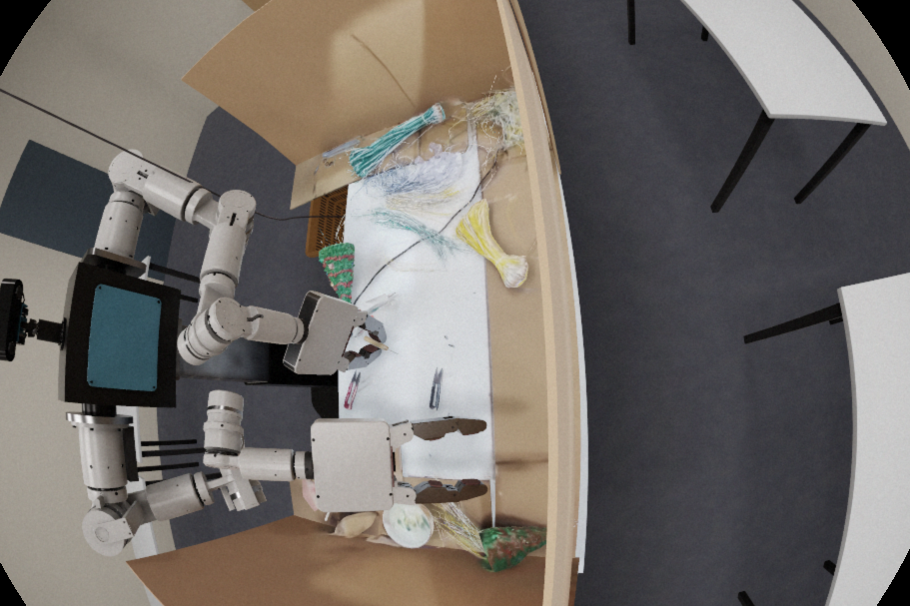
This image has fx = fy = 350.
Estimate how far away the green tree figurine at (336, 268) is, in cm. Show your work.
Actual span ≈ 12.9 cm
Edge pixels: (336, 242), (336, 292)
Span in pixels = 292 − 242 = 50 px
Depth = focal length × actual span ÷ span in pixels = 350 × 12.9 ÷ 50 = 90.3 cm
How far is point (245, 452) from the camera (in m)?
0.469
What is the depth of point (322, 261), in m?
0.880
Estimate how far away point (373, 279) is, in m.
0.907
